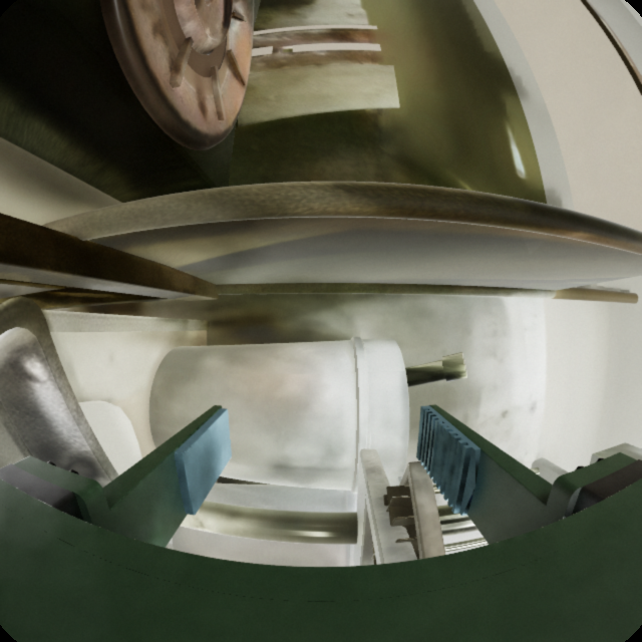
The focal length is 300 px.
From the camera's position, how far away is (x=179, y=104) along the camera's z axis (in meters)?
0.143

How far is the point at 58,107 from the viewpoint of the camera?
0.090 metres

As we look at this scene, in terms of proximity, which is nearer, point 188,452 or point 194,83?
point 188,452

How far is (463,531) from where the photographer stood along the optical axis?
0.172 m

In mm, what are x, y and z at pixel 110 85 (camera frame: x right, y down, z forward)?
(-103, -115, 92)

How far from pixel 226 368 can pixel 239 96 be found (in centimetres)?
27.5

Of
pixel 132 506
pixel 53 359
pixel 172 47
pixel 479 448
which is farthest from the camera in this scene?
pixel 172 47

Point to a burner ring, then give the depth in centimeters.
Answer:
(195,110), 16.7 centimeters

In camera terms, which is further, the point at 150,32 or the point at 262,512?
the point at 262,512

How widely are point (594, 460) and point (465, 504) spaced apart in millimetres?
277

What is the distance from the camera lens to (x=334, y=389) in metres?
0.253

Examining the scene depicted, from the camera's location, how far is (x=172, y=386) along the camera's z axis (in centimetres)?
26.4

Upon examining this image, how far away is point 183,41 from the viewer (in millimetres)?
130

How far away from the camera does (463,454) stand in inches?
3.02

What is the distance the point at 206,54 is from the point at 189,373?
0.291 meters

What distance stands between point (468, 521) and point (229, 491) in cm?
26.7

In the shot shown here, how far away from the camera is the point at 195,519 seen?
0.179 metres

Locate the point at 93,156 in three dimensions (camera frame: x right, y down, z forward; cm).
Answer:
(-15.9, -11.5, 14.9)
